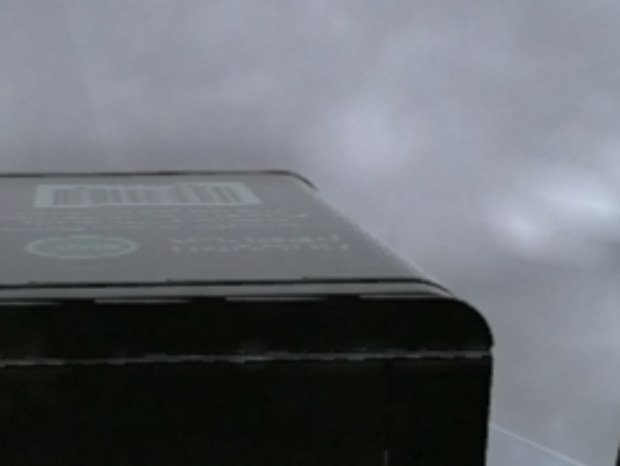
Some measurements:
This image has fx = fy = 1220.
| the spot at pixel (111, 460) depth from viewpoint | 111 millimeters |
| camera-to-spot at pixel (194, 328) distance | 110 millimeters |
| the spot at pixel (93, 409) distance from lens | 109 millimeters |
